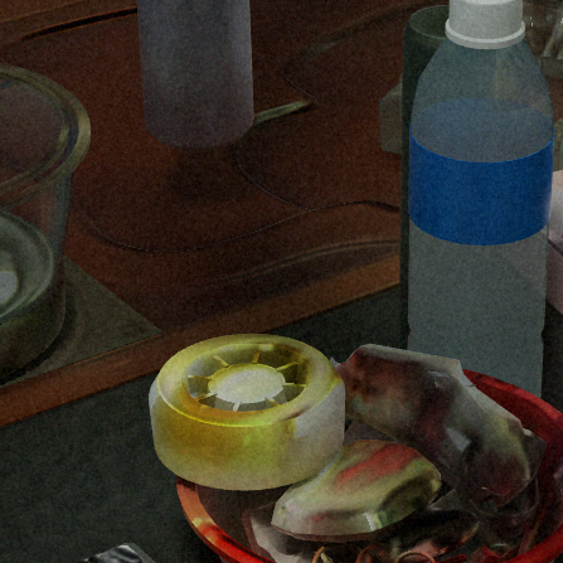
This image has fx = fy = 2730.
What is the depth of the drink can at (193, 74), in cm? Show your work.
Actual size ≈ 5.7 cm
Opposite edges: (141, 76), (251, 72)
Apparent size = √((251 - 141)² + (76 - 72)²) = 110 px
Distance = focal length × actual size / apparent size = 2730 × 5.7 / 110 = 141.5 cm
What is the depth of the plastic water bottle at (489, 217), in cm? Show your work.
Actual size ≈ 6.1 cm
Opposite edges: (409, 216), (548, 219)
Apparent size = √((548 - 409)² + (219 - 216)²) = 139 px
Distance = focal length × actual size / apparent size = 2730 × 6.1 / 139 = 119.8 cm
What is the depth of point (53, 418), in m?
1.278
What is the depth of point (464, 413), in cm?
113.1
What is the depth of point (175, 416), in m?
1.114
